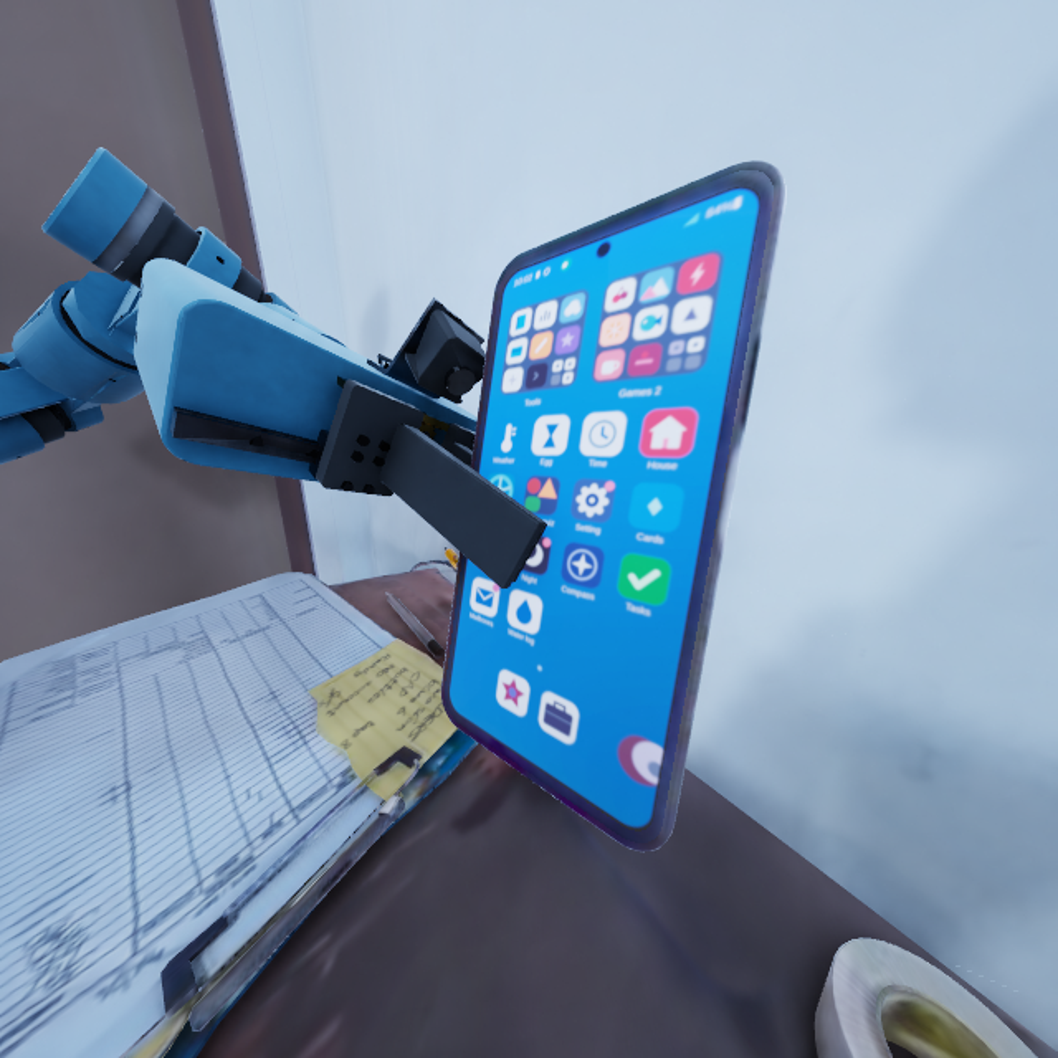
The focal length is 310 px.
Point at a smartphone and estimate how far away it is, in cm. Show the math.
Position in the image: (567, 660)
Edge pixels: (543, 788), (648, 200)
Size in the image = sqrt((648 - 543)**2 + (788 - 200)**2) = 597 px
Real size ~ 16.4 cm
Distance from the camera = focal length * real size / size in the image = 310 * 16.4 / 597 = 8.5 cm
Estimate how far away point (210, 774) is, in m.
0.165
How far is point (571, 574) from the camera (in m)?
0.088
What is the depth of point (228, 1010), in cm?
10.1
